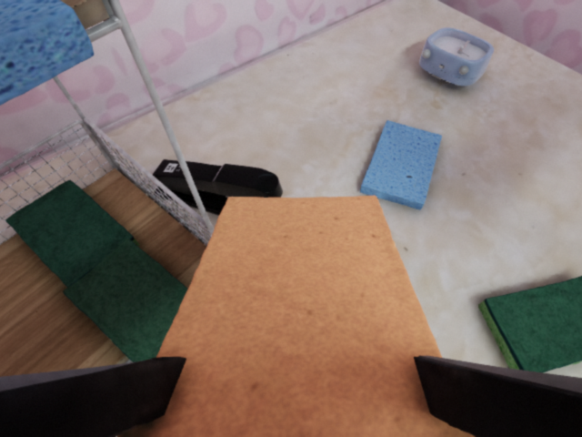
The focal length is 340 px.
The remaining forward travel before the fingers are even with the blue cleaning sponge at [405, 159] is 33 cm.
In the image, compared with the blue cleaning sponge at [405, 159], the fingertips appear lower.
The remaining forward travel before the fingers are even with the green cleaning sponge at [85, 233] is 25 cm.
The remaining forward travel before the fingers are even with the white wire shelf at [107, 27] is 6 cm.
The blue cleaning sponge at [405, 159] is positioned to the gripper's right.
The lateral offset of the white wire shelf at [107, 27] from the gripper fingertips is 8 cm left.
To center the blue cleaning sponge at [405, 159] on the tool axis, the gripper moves 11 cm right and 10 cm up.
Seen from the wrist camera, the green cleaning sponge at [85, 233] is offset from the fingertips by 22 cm left.
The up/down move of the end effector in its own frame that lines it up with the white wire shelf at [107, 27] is 12 cm up.
